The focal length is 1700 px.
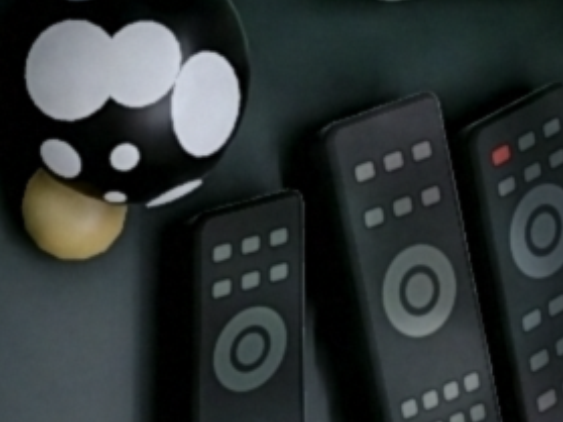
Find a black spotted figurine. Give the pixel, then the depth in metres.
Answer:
(105, 71), 0.489 metres

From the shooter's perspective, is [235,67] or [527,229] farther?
[527,229]

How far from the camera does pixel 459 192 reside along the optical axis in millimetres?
606

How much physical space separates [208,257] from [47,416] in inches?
2.80

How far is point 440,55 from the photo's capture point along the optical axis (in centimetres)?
62.2

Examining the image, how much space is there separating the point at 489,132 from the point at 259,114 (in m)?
0.083

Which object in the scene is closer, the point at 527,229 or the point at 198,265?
the point at 198,265

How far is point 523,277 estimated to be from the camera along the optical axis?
1.951 feet

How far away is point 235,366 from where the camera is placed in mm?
541

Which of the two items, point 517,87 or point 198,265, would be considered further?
point 517,87

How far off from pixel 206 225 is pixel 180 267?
0.017 meters

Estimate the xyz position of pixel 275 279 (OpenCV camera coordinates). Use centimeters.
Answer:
(-0.2, 2.2, 55.3)

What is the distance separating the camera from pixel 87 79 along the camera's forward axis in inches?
19.32

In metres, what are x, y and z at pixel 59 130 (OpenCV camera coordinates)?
(-0.065, -0.023, 0.502)

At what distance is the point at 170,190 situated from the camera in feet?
1.707

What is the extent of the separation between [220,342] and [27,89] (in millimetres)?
101

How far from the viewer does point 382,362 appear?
0.561 metres

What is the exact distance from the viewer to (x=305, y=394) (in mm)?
572
